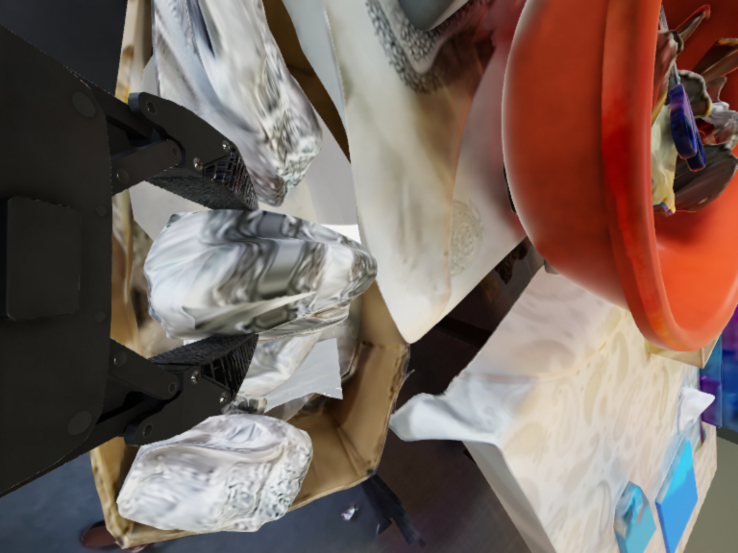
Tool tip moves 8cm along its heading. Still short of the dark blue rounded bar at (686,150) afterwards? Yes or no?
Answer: No.
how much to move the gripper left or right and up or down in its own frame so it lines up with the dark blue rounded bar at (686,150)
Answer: 310mm to the right and 93mm up.
